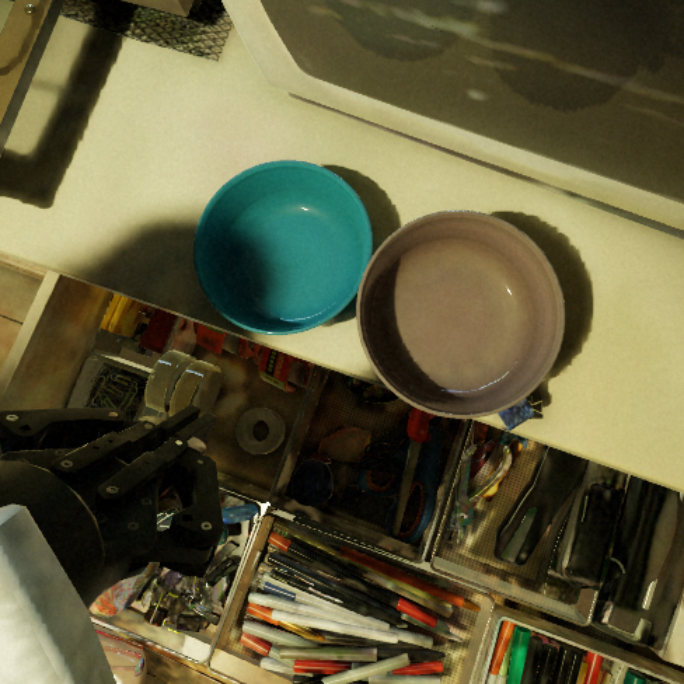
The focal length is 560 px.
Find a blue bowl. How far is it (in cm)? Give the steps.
Location: (293, 226)
Edge pixels: (193, 247), (372, 247)
Size in pixels = 372 - 193 = 179 px
True size: about 11.7 cm
Depth = focal length * true size / size in pixels = 560 * 11.7 / 179 = 36.6 cm
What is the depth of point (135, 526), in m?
0.25
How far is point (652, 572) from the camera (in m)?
0.47
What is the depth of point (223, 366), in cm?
59.9
